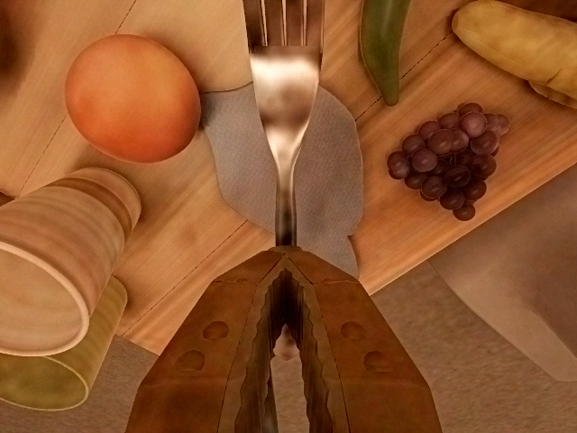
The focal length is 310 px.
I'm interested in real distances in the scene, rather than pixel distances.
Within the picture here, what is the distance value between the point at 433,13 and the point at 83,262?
251 mm

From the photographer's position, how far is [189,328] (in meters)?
0.08

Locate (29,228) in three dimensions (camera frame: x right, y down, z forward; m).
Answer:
(-0.131, 0.006, 0.158)

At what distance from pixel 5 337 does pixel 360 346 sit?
0.22 m

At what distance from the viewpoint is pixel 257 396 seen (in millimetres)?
86

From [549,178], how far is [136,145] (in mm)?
303

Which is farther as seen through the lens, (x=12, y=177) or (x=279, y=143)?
(x=12, y=177)

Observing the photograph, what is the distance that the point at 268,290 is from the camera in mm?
100

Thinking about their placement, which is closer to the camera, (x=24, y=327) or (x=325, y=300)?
(x=325, y=300)

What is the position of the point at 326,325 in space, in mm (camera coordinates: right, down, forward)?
(10, 29, 84)

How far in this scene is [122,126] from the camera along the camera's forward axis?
6.23 inches

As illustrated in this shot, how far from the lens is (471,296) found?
0.59 m

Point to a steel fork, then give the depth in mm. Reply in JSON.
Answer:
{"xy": [288, 76], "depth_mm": 103}

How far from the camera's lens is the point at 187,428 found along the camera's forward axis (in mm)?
62

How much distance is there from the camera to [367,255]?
0.960ft

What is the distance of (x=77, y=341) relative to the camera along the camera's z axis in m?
0.18

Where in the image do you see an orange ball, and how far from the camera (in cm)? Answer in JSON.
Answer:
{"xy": [141, 82], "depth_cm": 15.5}

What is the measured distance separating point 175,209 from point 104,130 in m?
0.11

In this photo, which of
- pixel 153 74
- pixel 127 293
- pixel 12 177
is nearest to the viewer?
pixel 153 74
